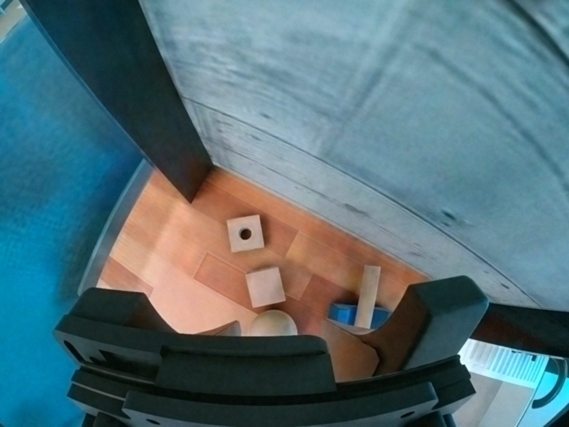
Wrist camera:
<question>Edge to edge, how wide is the wooden cube @ (266, 285) (meters)? Just the number.</question>
<answer>0.028</answer>
<question>Edge to edge, how wide is the square block @ (234, 224) (meters)? Just the number.</question>
<answer>0.030</answer>
